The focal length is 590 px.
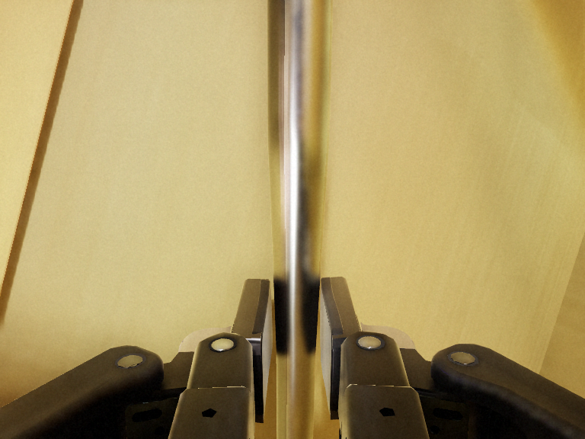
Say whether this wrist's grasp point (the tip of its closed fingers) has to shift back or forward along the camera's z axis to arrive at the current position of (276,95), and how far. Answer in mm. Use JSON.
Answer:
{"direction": "back", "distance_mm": 28}

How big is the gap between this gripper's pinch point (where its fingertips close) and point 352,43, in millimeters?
83

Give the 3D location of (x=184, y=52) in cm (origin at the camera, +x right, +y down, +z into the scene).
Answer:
(-2.7, -4.2, 14.9)

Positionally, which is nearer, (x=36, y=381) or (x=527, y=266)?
(x=36, y=381)

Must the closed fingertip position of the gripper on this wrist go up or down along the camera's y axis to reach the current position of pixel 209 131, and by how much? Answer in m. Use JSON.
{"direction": "up", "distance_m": 0.049}

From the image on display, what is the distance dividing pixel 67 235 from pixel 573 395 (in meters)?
0.113

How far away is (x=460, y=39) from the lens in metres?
0.214

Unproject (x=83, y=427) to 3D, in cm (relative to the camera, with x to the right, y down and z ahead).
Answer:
(-4.0, 4.0, 11.4)

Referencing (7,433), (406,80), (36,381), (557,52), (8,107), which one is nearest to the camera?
(7,433)

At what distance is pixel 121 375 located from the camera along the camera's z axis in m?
0.111

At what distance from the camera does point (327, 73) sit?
14.0cm

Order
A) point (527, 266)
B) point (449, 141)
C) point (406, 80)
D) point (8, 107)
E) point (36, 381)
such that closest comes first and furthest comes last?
point (8, 107) < point (36, 381) < point (406, 80) < point (449, 141) < point (527, 266)

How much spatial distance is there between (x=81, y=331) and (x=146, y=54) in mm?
71

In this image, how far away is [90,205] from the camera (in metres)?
0.144

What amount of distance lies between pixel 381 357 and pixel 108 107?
8.5 cm

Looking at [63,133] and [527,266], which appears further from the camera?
[527,266]

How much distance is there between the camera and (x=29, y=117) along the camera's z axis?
0.127 m

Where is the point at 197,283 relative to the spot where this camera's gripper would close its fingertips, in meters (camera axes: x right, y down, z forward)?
(-0.028, -0.007, 0.001)

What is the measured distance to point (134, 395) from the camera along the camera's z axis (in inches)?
4.36

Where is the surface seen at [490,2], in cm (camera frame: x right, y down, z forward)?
(7.4, -8.0, 21.9)

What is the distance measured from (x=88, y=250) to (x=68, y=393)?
0.158ft

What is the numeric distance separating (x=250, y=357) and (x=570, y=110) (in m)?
0.219

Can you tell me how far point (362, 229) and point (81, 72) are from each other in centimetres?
10.7

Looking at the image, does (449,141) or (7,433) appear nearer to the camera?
(7,433)

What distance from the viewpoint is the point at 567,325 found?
0.307 m

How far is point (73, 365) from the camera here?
0.151m

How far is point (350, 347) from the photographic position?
12.0 cm
